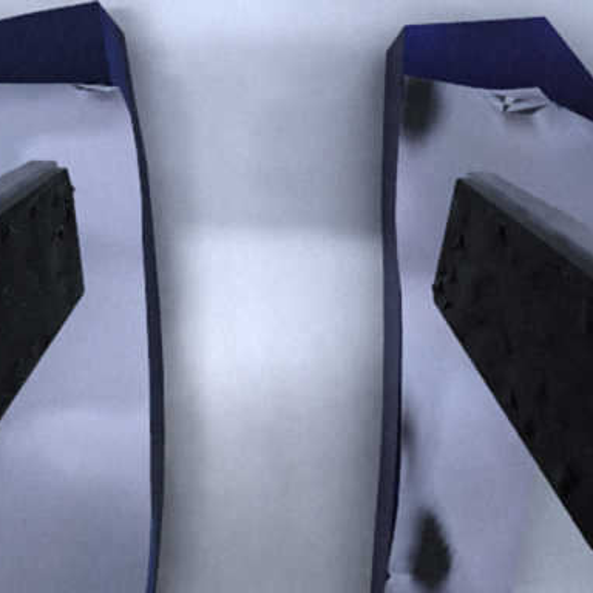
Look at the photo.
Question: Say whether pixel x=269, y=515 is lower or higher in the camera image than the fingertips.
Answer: lower

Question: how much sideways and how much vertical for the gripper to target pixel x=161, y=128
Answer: 29 mm left, then 5 mm up

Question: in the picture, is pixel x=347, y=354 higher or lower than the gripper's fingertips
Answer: lower

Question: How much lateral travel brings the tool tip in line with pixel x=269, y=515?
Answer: 3 mm right

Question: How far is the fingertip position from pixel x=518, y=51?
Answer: 85 mm

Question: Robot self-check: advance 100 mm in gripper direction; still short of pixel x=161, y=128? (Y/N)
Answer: N

